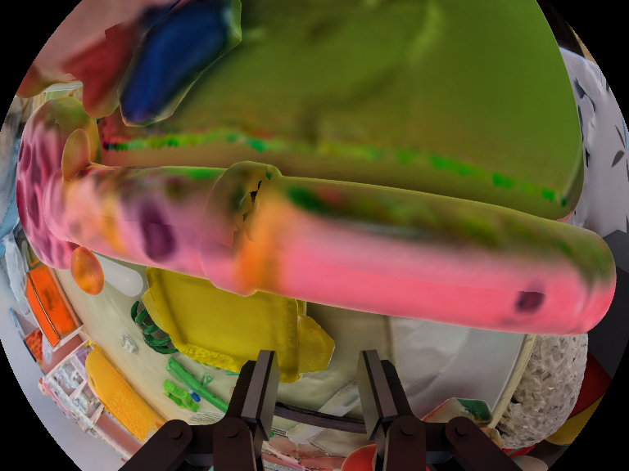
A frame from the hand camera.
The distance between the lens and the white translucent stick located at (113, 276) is 5 inches.
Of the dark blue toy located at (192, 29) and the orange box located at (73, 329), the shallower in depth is the dark blue toy.
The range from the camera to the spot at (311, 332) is 4 inches.
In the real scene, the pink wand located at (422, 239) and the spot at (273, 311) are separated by 4 inches, point to point.
